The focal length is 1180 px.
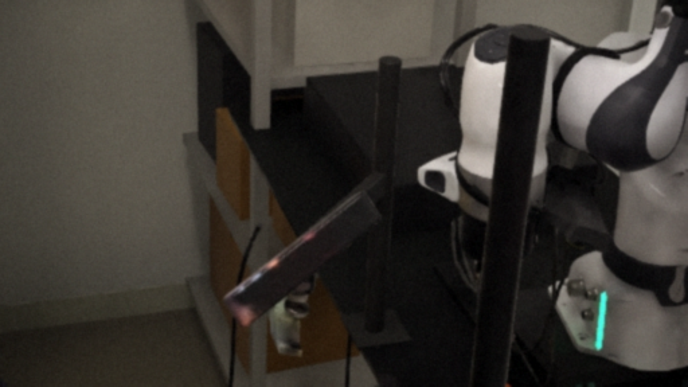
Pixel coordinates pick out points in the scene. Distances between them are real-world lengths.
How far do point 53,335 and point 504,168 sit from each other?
241.5cm

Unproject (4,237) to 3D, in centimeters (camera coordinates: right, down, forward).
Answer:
(-83.8, 10.8, 291.3)

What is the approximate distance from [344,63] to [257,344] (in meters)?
0.60

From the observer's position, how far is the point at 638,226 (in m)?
1.39

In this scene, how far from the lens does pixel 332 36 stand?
7.216ft

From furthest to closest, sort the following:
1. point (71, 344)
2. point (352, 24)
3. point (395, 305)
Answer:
point (71, 344) → point (352, 24) → point (395, 305)

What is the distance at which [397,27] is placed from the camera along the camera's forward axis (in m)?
2.23

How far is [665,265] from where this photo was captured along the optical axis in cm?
139.1

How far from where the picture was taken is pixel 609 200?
1.97 meters

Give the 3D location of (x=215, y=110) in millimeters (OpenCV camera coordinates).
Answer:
(-296, -190, 2719)

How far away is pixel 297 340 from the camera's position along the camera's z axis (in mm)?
1183

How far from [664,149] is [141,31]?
74.13 inches

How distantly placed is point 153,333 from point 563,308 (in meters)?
1.72

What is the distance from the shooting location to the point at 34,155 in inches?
111.91

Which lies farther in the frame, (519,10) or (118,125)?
(519,10)

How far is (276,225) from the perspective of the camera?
98.02 inches

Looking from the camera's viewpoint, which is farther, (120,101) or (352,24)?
(120,101)
